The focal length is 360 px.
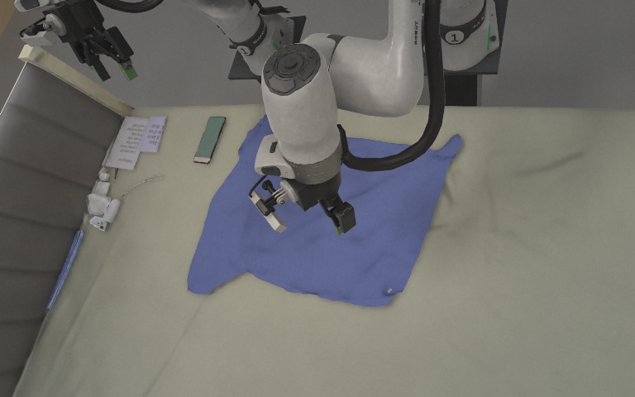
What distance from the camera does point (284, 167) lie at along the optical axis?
516 millimetres

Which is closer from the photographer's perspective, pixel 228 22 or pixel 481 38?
pixel 481 38

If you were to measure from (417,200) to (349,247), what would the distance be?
205 mm

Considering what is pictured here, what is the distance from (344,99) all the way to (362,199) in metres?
0.483

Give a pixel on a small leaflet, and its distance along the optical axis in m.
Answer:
(148, 140), 1.331 m

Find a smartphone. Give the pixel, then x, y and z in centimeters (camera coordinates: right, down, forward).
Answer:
(215, 131), at (-34.3, -22.4, 121.4)

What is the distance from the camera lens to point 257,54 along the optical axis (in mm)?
1125

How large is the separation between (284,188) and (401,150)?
48.0cm

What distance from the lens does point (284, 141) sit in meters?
0.458

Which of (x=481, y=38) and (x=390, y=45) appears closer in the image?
(x=390, y=45)

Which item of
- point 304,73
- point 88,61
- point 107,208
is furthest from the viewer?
point 107,208

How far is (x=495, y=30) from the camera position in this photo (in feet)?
3.034

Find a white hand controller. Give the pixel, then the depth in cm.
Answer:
(103, 222), 126.1 cm

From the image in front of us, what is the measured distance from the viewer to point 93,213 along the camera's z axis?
131.5 centimetres

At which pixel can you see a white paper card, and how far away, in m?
(120, 156), 1.353 m

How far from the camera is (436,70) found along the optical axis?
1.636 feet

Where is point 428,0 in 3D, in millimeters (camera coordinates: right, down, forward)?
(134, -239, 437)

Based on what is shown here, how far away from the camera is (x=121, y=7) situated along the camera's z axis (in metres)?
0.747

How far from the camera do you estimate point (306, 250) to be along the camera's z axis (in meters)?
0.948

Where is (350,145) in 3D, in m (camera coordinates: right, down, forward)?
(0.093, -0.148, 1.003)

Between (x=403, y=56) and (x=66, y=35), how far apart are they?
2.214ft
